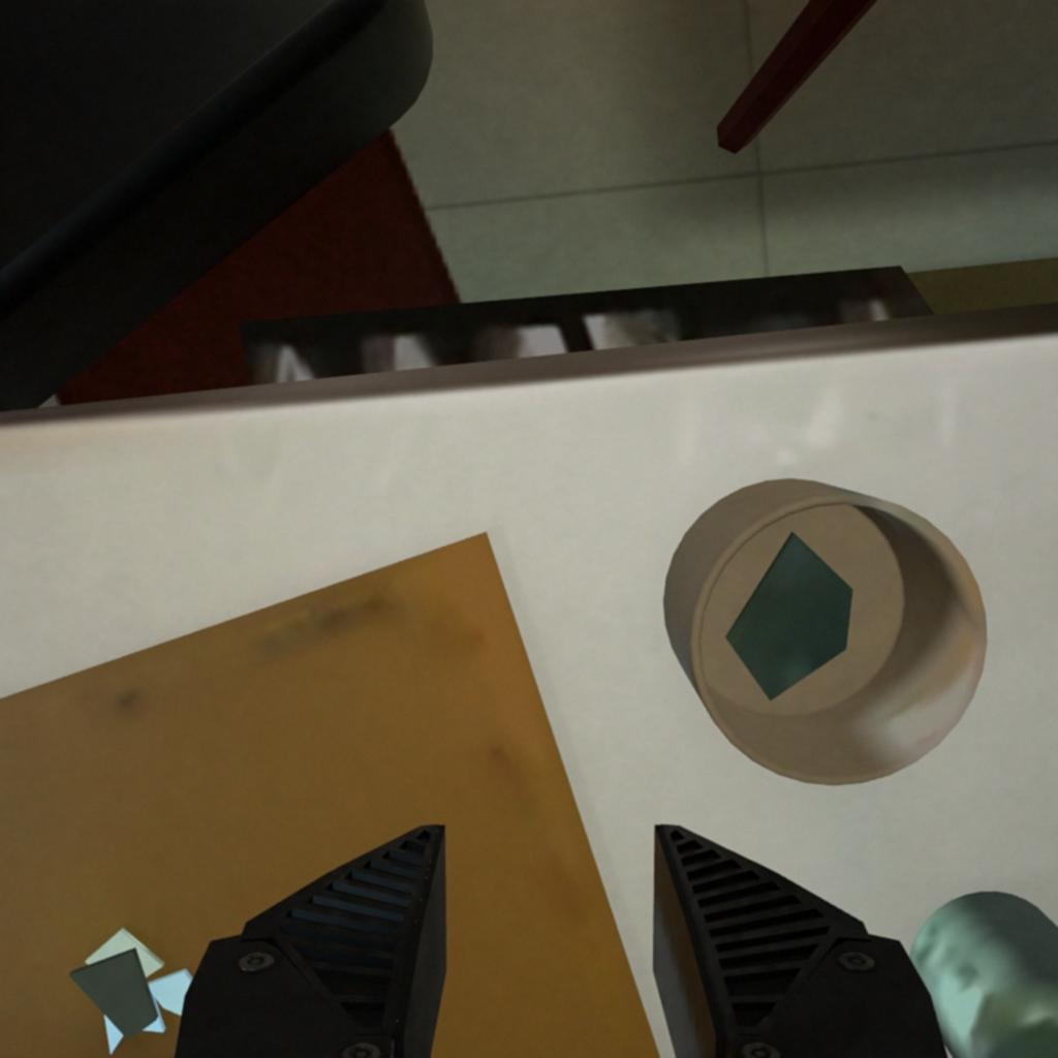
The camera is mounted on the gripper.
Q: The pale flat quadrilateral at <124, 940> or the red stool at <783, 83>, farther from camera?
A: red stool
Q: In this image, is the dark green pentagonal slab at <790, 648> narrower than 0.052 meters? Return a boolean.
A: true
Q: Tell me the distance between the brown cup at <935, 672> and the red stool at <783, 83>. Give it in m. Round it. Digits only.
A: 0.65
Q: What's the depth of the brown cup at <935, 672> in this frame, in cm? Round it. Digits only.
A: 24
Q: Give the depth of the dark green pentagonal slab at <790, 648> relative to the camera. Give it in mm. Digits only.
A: 261
